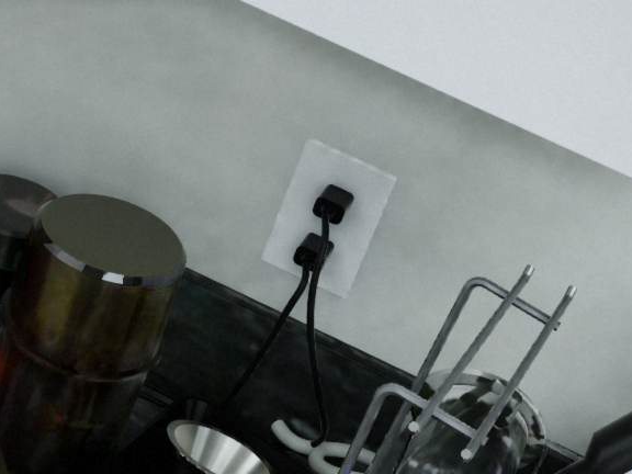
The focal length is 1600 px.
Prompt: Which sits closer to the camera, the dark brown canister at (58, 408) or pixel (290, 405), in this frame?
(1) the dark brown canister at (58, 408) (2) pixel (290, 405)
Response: (1)

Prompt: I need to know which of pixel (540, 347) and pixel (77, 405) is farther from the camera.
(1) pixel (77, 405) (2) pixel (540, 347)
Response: (1)

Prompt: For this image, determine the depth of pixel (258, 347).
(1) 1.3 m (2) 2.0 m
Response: (1)

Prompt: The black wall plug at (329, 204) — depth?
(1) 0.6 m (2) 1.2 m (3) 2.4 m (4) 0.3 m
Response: (2)

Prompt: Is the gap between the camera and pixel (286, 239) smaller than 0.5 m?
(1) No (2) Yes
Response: (1)

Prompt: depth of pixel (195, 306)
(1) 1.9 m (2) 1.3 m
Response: (2)

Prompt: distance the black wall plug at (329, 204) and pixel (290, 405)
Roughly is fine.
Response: 0.2 m.

